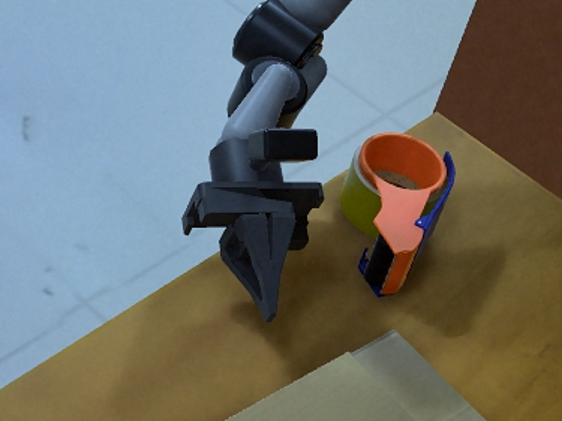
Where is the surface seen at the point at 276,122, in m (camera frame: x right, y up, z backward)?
(-0.004, 0.071, -1.030)

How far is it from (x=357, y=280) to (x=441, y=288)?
3.01 inches

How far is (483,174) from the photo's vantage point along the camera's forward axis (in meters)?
1.243

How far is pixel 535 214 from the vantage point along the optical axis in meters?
1.217

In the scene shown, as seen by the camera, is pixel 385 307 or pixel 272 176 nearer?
pixel 272 176

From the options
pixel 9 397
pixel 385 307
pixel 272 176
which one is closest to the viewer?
pixel 9 397

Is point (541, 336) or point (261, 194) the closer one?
point (261, 194)

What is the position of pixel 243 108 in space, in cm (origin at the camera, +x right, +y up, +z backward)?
(-3.0, 8.2, -102.2)

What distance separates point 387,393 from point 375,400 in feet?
0.044

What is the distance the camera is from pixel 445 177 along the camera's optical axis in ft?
3.777

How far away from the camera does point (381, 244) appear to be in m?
1.063

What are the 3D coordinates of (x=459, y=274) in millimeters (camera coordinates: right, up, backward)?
(158, -57, -1135)

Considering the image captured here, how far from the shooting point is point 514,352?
3.550ft

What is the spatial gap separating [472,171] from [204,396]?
40.2 centimetres

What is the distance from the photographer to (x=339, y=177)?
1.194 m

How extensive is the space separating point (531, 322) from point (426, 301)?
0.311 feet

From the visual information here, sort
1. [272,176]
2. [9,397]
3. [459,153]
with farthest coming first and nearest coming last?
[459,153]
[272,176]
[9,397]

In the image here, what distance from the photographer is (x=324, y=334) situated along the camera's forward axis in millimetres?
1050

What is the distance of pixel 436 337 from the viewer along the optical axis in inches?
42.32

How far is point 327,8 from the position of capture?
1082 millimetres

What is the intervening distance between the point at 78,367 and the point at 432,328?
302 millimetres
